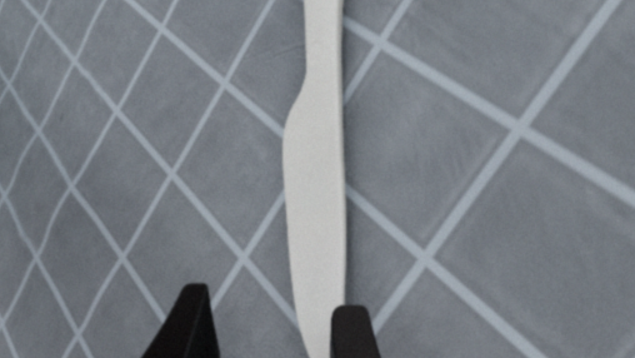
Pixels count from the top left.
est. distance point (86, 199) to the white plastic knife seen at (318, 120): 119 millimetres
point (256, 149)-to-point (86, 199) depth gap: 49 millimetres
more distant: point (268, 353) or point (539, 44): Point (268, 353)
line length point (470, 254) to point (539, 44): 52 millimetres
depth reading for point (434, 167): 135 millimetres
